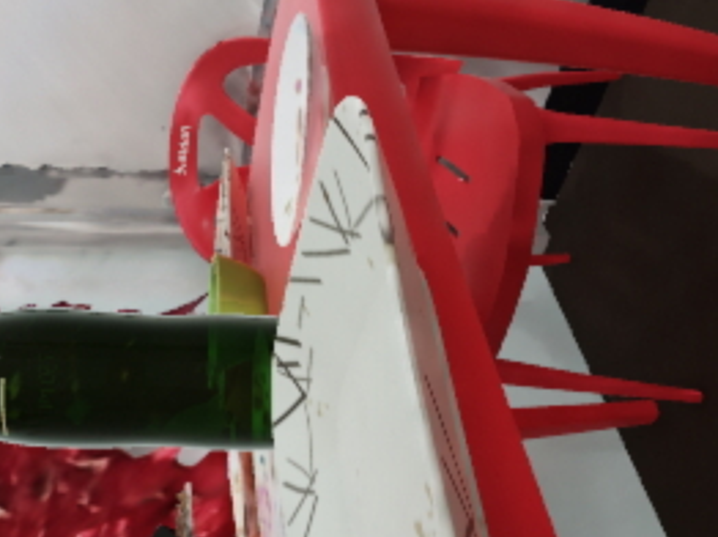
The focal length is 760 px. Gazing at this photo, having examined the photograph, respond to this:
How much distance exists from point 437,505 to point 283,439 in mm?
225

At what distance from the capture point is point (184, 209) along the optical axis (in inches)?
49.96

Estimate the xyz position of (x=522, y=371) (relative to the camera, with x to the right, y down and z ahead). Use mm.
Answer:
(224, 143, 1023)

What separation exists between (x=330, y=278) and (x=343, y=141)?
0.207 ft

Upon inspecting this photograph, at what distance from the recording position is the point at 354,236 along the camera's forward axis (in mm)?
261

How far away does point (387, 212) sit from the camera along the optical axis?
183 millimetres

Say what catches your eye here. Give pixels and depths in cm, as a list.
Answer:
- green soda bottle (86, 393): 37.6 cm
- red chair (491, 138): 88.9 cm
- white square plate (385, 508): 25.2 cm

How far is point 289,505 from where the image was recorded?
0.34 meters

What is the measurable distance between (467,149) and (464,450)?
0.82 metres

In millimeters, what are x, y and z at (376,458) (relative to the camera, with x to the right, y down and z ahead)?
(5, 66, 261)

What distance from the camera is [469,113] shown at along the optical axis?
95.8 cm

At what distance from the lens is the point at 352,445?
29.6 cm

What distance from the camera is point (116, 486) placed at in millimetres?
989

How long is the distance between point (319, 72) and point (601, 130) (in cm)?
59.2

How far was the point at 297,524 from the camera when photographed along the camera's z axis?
331 millimetres
